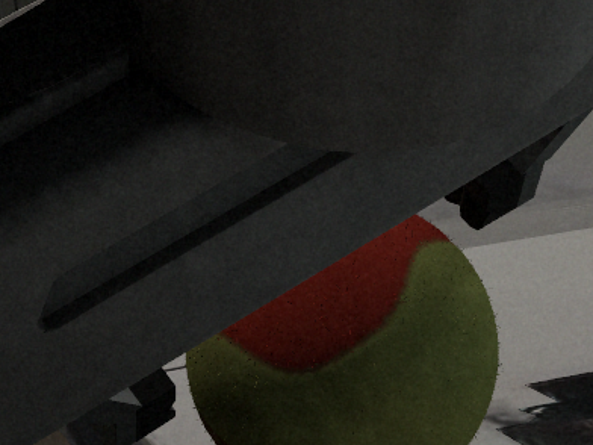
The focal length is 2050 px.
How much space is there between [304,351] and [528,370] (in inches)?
5.49

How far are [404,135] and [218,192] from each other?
4.4 cm

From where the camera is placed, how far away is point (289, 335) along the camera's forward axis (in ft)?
1.336

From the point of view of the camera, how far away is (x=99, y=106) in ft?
1.002

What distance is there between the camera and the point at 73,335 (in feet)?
1.083

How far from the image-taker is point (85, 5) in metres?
0.293

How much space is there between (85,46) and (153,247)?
4.8 cm

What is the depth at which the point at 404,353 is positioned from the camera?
40.7 cm

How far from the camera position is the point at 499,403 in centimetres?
50.5

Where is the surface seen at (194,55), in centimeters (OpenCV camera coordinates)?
(-1.5, -2.4, 29.3)

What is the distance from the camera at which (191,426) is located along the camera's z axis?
1.665ft

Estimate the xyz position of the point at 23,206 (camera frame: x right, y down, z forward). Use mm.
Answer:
(-40, -2, 296)

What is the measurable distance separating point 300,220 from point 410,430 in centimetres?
7.7

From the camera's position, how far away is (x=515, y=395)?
1.676 ft

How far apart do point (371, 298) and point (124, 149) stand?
11.6cm

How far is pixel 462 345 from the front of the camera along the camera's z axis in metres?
0.415

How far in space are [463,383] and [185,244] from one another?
0.101 meters

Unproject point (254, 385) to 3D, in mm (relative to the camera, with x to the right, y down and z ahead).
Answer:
(-8, 33, 411)
